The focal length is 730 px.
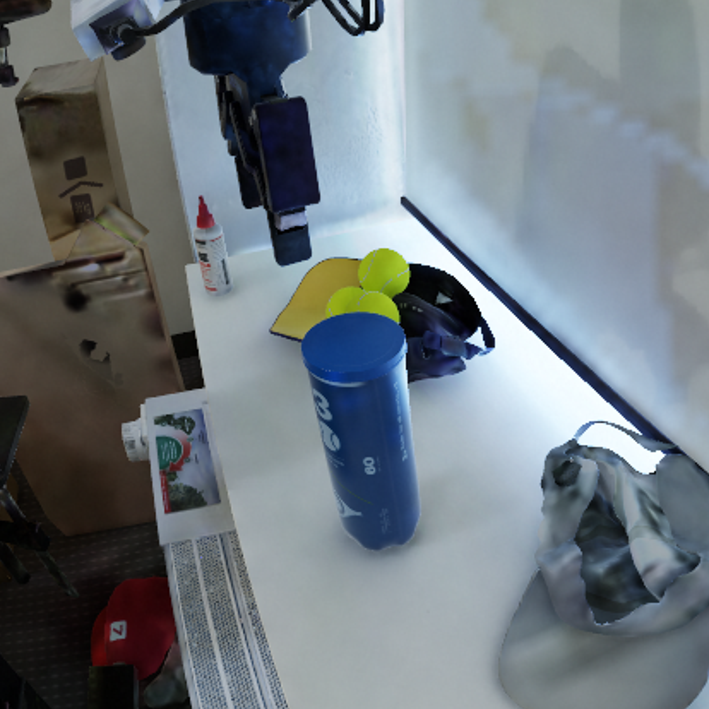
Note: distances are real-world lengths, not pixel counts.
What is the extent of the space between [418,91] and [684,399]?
1.916 feet

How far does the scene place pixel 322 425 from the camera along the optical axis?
0.572 metres

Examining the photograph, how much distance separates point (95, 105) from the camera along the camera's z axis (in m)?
1.270

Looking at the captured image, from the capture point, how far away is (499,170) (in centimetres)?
79.5

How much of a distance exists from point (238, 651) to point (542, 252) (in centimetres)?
55.1

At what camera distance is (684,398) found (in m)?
0.595

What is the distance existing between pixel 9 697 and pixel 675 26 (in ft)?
3.449

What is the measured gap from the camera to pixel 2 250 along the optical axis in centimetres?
192.1

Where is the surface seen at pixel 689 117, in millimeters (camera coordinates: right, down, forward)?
(255, -174, 491)

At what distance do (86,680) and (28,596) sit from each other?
0.920 ft

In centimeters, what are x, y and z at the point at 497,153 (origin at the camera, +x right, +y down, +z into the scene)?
(16.1, -22.6, 78.9)

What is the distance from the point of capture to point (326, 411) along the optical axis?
55.4 cm

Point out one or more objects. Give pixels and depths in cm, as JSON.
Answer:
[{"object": "grey cap", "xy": [596, 530], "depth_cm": 60.2}]

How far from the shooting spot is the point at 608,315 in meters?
0.672

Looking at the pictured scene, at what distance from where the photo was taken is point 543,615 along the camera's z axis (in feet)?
1.828
